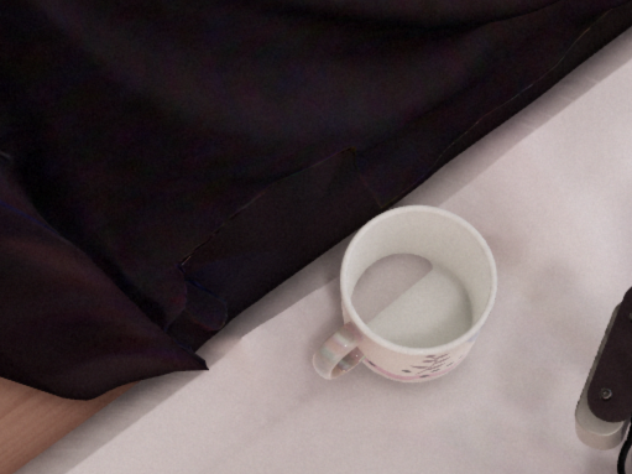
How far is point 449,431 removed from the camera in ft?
3.044

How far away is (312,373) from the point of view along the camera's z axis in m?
0.937

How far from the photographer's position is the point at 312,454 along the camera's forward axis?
3.030ft

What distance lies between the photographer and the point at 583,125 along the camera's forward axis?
0.962m

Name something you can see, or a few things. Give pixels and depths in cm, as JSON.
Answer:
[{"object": "coffee cup", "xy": [412, 322], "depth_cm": 94.6}]

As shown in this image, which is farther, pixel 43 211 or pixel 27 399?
pixel 27 399

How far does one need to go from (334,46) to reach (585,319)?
0.727 ft

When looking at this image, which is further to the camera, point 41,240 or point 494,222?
point 494,222

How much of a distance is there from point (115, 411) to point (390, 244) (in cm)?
18.3

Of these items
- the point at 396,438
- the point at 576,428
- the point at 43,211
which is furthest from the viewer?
the point at 396,438

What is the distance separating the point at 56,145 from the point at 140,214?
91 millimetres

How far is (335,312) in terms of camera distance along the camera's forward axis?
934 millimetres

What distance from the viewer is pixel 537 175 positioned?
95.4 centimetres

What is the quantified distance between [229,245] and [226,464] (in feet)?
0.413

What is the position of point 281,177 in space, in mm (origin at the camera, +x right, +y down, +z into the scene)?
(-19, -33, 897)

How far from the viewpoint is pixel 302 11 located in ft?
2.687

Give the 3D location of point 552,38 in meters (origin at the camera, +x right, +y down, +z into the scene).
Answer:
(0.138, -0.116, 0.969)

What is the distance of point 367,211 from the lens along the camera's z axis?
958 mm
